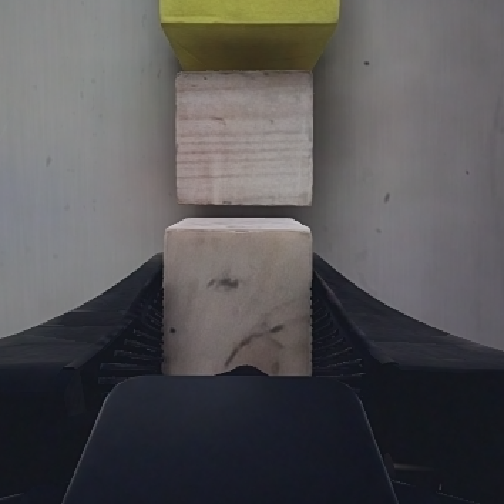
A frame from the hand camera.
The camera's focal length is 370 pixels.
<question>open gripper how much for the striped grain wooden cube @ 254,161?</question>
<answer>5 centimeters</answer>
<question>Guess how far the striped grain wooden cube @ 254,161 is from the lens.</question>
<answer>13 centimeters</answer>
